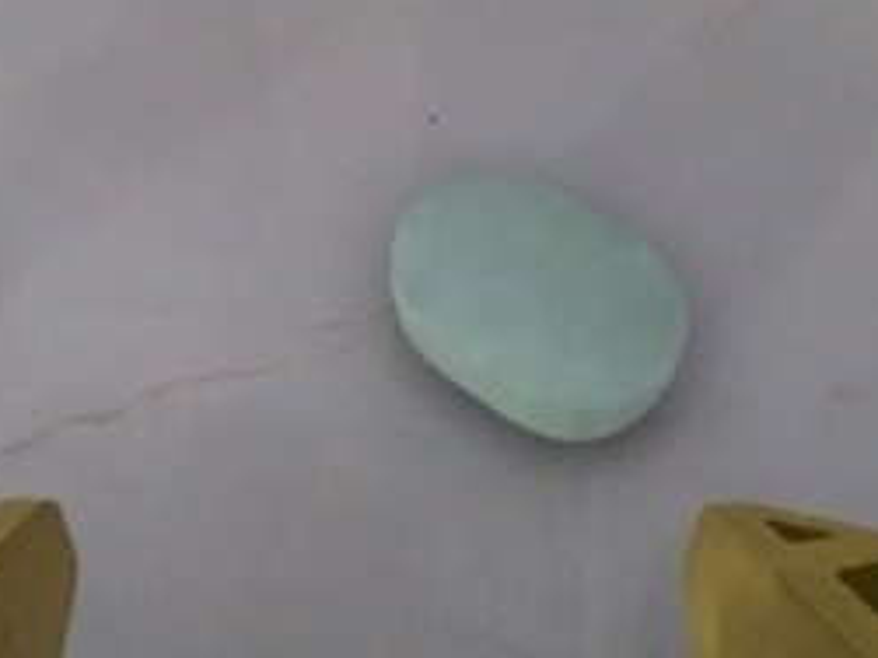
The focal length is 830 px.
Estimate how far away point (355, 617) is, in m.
0.145
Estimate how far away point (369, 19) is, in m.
0.229
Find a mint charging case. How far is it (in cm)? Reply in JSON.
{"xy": [473, 278], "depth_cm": 15.0}
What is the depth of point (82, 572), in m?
0.149
